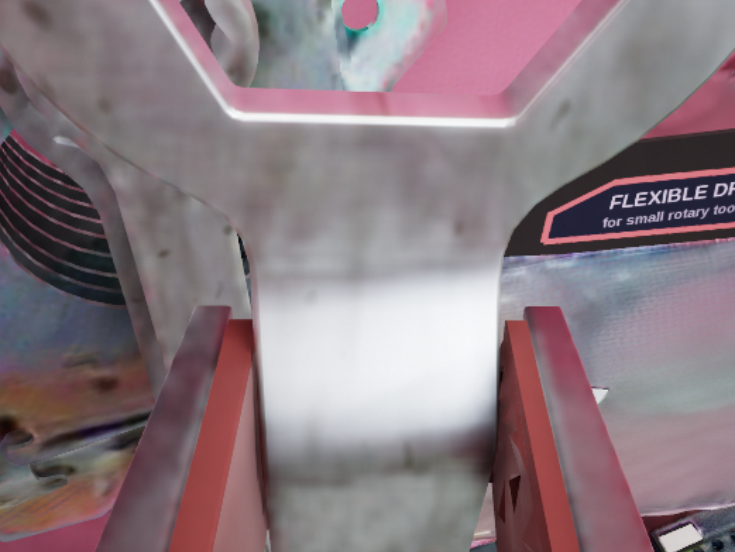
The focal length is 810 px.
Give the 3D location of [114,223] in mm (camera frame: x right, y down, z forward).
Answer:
(-37, -8, 120)

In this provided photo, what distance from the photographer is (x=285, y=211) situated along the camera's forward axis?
0.068 m

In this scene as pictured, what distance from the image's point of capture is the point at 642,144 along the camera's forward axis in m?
0.218

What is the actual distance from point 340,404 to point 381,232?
17mm

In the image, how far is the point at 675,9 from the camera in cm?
6.0

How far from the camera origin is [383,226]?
2.76 inches

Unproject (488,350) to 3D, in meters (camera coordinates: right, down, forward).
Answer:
(0.011, 0.007, 0.077)

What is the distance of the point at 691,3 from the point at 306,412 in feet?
0.154

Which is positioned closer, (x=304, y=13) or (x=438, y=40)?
(x=304, y=13)

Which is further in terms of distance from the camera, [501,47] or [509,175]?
[501,47]

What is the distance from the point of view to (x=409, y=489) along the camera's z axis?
81mm

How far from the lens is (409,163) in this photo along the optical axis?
66 mm

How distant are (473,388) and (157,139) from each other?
0.037m

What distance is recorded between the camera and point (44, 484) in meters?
0.181

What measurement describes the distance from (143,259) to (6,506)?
0.100 m

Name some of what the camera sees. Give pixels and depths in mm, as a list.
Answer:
- large hex ring wrench (359, 233): 70 mm

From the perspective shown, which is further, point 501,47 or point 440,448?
point 501,47

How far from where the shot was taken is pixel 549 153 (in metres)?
0.067
